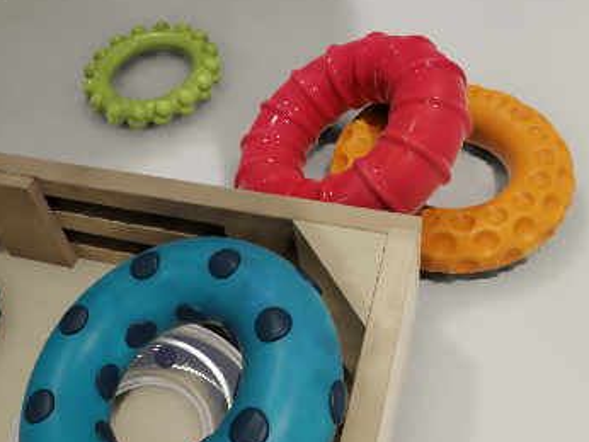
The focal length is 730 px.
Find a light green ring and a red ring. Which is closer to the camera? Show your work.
Light green ring: at (118, 107), depth ≈ 33.8 cm
Red ring: at (411, 75), depth ≈ 25.3 cm
Compare the depths: 25.3 < 33.8
Answer: red ring
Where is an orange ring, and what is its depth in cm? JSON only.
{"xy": [523, 143], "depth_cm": 27.0}
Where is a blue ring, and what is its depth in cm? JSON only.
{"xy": [99, 345], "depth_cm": 21.7}
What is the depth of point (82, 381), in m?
0.21
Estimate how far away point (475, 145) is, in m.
0.30
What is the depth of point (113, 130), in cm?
34.7
